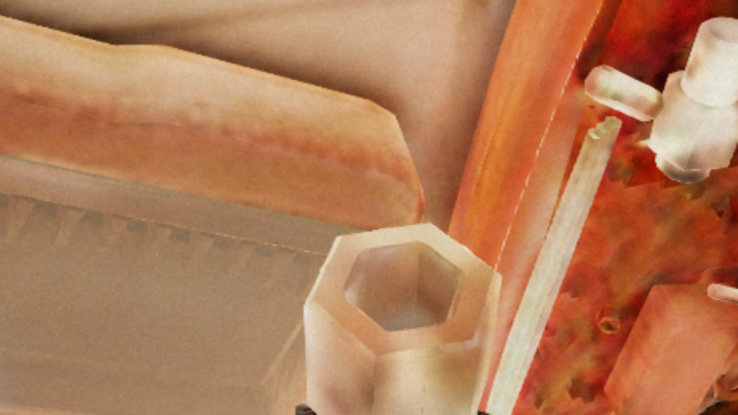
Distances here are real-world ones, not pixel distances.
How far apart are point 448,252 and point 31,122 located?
0.118 meters

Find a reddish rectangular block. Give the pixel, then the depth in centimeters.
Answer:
(679, 315), 26.1 centimeters

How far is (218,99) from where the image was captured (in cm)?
21.2

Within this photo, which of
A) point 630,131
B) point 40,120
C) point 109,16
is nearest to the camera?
point 40,120

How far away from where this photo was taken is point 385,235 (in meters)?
0.101

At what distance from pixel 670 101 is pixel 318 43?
7.3cm

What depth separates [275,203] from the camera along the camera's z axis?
221 mm

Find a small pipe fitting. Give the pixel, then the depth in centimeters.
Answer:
[708,144], 22.3 centimeters

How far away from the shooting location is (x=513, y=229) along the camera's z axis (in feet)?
0.916

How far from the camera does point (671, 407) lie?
0.931ft

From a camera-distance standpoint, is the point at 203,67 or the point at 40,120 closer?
the point at 40,120

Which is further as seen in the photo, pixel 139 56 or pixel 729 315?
pixel 729 315

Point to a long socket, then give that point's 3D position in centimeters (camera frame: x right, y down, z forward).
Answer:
(385, 361), at (0.1, 1.3, 9.2)

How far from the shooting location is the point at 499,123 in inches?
8.61

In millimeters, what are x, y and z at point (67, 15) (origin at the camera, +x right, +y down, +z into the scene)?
(-59, -38, 214)

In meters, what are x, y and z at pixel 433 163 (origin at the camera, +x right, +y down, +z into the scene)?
(0.015, -0.010, 0.262)

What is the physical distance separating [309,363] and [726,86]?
0.470 ft

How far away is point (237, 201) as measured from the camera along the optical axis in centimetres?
21.8

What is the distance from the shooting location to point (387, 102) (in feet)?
0.809
